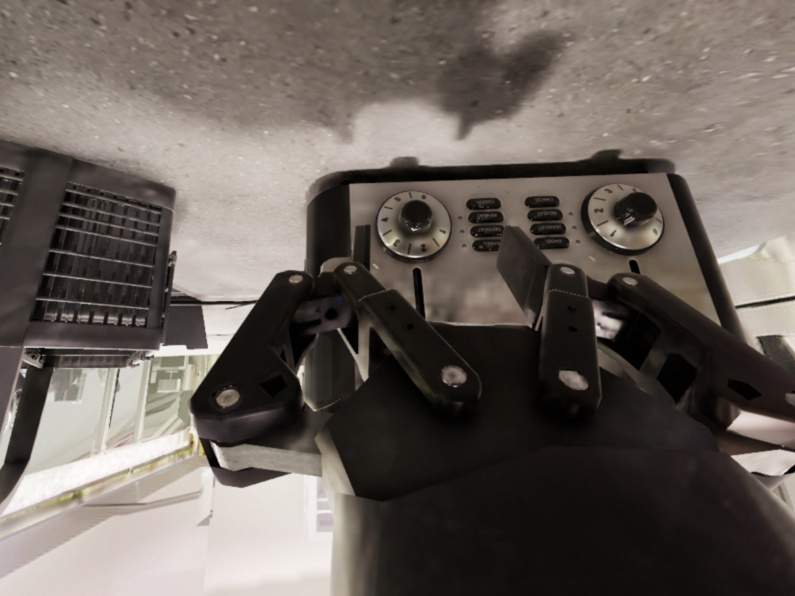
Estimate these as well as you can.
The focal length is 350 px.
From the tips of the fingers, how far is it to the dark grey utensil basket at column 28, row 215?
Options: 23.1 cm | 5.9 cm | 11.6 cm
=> 23.1 cm
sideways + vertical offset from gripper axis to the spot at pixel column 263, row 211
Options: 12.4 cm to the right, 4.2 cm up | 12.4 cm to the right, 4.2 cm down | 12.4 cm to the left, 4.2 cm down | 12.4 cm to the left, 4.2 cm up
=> 12.4 cm to the left, 4.2 cm down
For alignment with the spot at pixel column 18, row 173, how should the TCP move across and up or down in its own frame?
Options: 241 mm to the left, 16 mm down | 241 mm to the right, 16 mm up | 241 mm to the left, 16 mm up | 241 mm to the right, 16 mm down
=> 241 mm to the left, 16 mm up
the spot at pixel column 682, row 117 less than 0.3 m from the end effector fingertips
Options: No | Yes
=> Yes
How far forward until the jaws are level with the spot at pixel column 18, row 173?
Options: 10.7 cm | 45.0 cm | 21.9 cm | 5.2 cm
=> 5.2 cm
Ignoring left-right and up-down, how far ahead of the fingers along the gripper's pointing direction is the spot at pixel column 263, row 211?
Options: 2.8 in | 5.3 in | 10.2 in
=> 5.3 in
